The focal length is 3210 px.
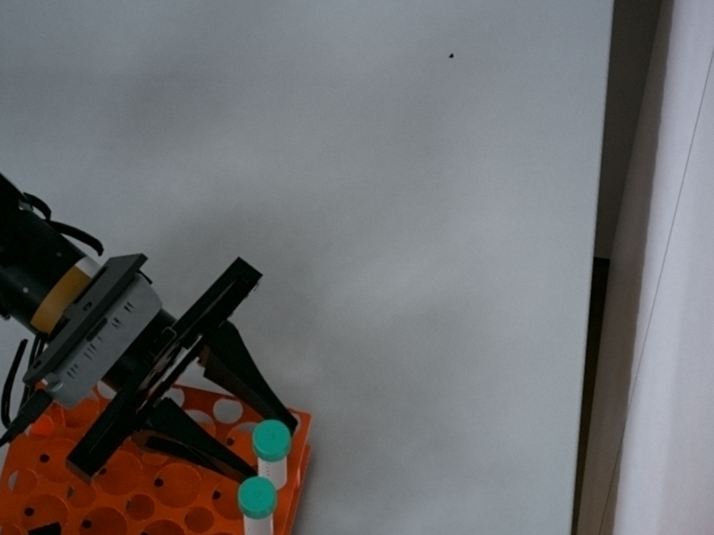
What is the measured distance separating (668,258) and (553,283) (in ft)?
0.92

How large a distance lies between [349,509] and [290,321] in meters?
0.13

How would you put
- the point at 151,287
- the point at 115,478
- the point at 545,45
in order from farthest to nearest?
the point at 545,45 > the point at 115,478 > the point at 151,287

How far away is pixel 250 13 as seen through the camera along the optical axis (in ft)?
6.99

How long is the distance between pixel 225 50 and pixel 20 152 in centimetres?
15.3

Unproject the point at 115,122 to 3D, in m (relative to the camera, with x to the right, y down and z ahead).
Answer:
(-0.158, -0.094, 2.093)

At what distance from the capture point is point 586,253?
2.06 meters

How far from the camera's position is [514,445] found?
200.1cm

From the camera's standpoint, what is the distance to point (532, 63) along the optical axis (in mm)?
2117

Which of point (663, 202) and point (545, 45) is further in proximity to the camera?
point (545, 45)

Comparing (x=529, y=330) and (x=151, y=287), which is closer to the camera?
(x=151, y=287)

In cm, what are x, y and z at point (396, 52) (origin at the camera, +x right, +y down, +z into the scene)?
(2.6, -14.2, 211.9)

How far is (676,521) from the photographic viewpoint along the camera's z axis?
1386 millimetres

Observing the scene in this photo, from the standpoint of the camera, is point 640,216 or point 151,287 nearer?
point 151,287

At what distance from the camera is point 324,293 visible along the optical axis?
6.704ft

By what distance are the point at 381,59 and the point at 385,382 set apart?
232mm

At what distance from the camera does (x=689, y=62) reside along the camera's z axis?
183.8 cm

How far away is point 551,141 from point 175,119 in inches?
9.67

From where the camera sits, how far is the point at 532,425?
2.01 meters

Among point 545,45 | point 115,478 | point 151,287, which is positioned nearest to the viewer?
point 151,287

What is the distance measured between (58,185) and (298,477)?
26.3cm

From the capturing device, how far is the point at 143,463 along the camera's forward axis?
6.331ft

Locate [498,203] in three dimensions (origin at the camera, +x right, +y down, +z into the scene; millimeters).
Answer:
(92, -41, 2072)
